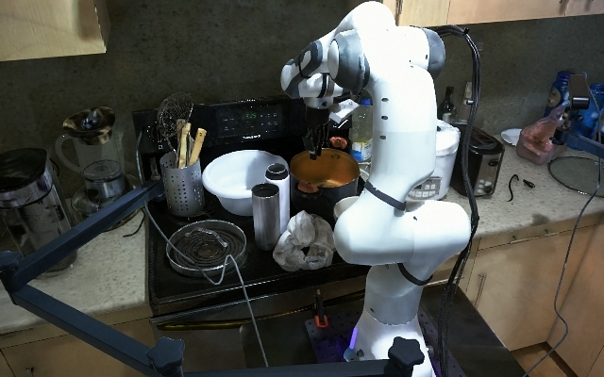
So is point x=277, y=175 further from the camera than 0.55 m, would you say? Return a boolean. True
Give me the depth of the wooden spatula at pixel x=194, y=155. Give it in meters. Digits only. 1.4
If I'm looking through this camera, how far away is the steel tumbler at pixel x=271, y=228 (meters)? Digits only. 1.3
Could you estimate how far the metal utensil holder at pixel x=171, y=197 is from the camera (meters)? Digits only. 1.4
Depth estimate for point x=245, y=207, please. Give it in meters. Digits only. 1.5
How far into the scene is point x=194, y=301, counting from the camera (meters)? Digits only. 1.2
